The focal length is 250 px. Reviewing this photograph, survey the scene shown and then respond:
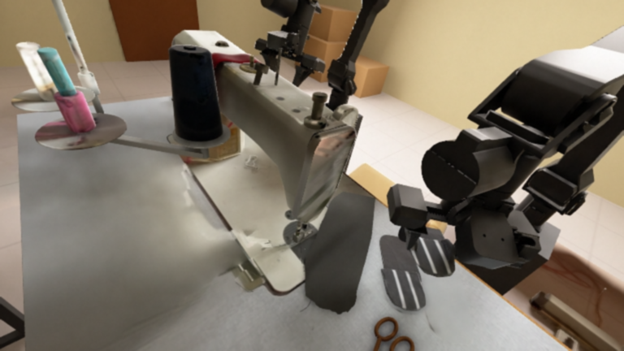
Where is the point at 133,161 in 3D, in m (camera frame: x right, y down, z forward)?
(-0.385, -0.031, 0.549)

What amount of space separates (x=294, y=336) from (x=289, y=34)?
574mm

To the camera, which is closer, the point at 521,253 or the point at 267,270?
the point at 521,253

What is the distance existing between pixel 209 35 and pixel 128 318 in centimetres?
51.7

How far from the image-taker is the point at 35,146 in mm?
537

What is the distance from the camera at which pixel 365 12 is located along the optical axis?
74.3 centimetres

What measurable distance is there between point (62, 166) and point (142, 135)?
16.6 cm

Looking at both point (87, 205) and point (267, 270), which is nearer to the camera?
point (267, 270)

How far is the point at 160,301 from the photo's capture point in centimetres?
34.4

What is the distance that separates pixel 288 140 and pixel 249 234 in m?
0.209

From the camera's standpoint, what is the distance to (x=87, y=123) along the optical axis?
1.366 ft

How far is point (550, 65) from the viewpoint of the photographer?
0.228 m

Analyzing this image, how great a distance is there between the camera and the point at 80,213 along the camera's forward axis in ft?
1.411

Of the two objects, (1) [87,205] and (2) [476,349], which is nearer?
(2) [476,349]

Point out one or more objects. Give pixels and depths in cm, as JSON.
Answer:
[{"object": "dark thread cone", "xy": [197, 71], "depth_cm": 33.6}, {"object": "thread stand", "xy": [48, 134], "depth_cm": 40.4}, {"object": "turquoise thread spool", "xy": [55, 65], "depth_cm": 35.8}, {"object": "sewing machine", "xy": [322, 138], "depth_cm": 29.0}, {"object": "orange handled scissors", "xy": [380, 337], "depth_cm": 34.5}, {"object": "pink thread spool", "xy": [80, 121], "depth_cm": 40.7}]

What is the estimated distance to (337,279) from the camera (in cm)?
40.5

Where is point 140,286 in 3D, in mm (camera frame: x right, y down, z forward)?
(-239, 155, 355)

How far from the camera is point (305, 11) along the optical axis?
593 millimetres
